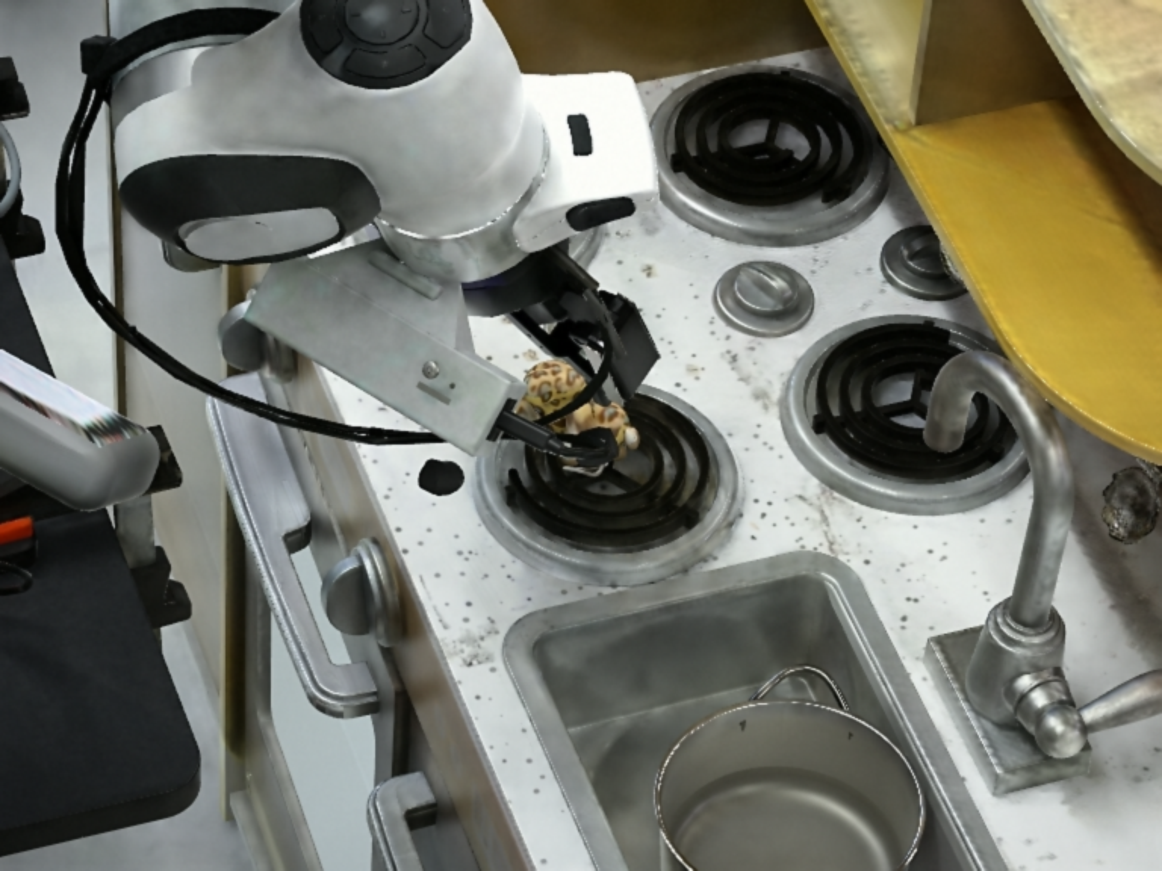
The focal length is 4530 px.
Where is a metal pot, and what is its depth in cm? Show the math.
Position in the image: (804, 759)
Edge pixels: (659, 767), (913, 767)
Span in pixels = 913 − 659 = 254 px
Actual span ≈ 12.2 cm
Distance = focal length × actual span ÷ span in pixels = 4530 × 12.2 ÷ 254 = 217.6 cm
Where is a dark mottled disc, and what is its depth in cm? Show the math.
Position in the image: (1129, 496)
Edge pixels: (1131, 467), (1131, 543)
Span in pixels = 543 − 467 = 76 px
Actual span ≈ 3.7 cm
Distance = focal length × actual span ÷ span in pixels = 4530 × 3.7 ÷ 76 = 220.5 cm
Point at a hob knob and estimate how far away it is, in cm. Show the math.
Position in the image: (776, 294)
Edge pixels: (733, 284), (798, 298)
Span in pixels = √((798 − 733)² + (298 − 284)²) = 66 px
Actual span ≈ 3.5 cm
Distance = focal length × actual span ÷ span in pixels = 4530 × 3.5 ÷ 66 = 240.2 cm
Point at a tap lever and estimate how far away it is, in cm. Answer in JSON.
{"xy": [1055, 731], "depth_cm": 212.5}
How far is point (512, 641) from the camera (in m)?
2.206
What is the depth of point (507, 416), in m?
2.003
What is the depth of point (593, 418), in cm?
225.0
